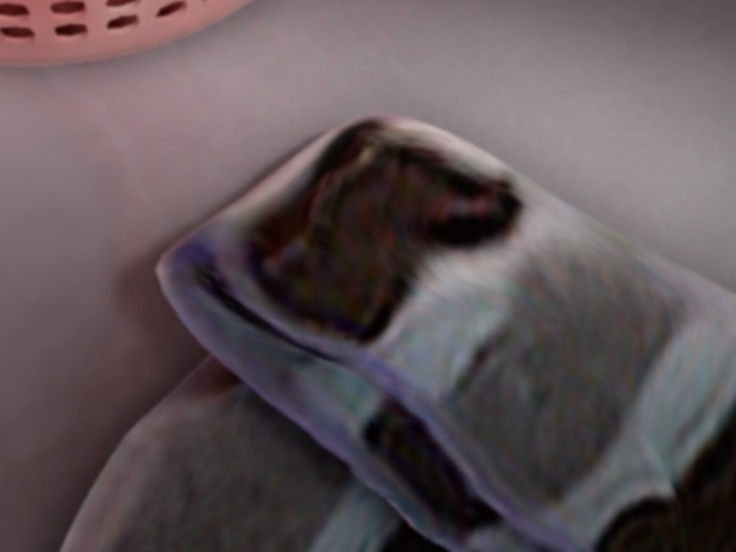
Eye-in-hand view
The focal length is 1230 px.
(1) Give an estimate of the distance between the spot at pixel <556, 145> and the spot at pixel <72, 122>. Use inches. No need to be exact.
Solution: 5 inches
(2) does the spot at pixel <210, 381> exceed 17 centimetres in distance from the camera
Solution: yes
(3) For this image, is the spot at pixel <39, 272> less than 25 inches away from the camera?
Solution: yes
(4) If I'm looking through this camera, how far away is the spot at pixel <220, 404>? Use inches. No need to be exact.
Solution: 11 inches
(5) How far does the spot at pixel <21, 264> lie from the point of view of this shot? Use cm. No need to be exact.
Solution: 31 centimetres
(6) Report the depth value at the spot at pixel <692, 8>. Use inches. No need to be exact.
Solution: 15 inches
